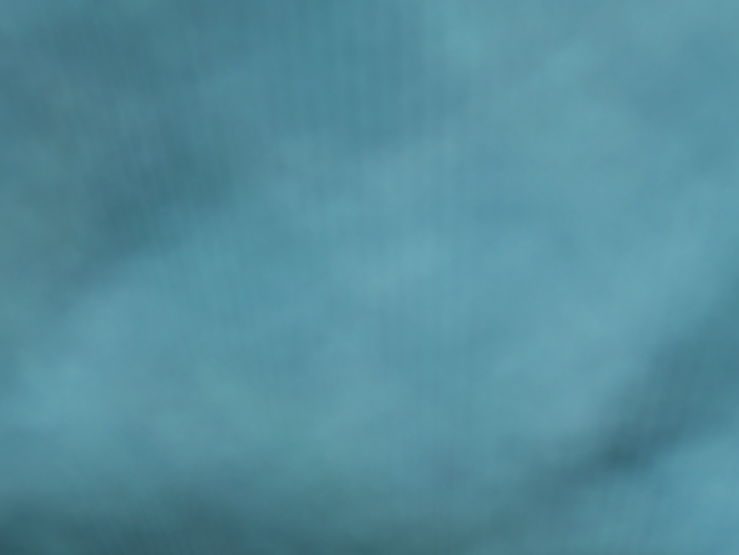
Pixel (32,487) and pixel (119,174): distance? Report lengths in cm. about 5.3 cm
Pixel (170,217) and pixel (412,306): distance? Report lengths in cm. about 3.4 cm
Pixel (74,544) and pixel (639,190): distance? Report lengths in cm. about 9.5 cm
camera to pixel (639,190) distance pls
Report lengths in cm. about 15.2 cm
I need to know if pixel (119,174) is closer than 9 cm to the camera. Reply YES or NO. NO
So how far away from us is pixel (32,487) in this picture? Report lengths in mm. about 170 mm
